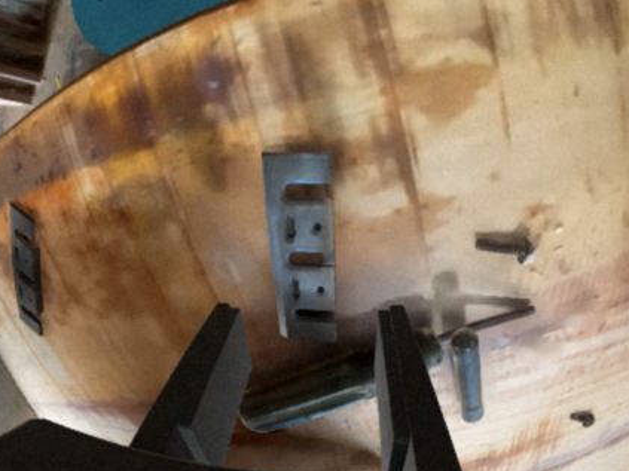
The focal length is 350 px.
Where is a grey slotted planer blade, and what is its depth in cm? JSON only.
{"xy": [308, 229], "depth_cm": 13.2}
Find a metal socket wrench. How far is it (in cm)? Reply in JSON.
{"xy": [473, 406], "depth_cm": 16.1}
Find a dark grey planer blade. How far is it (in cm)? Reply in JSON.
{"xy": [26, 288], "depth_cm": 14.1}
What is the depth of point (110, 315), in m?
0.154
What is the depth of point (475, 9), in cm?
10.4
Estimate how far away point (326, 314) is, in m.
0.154
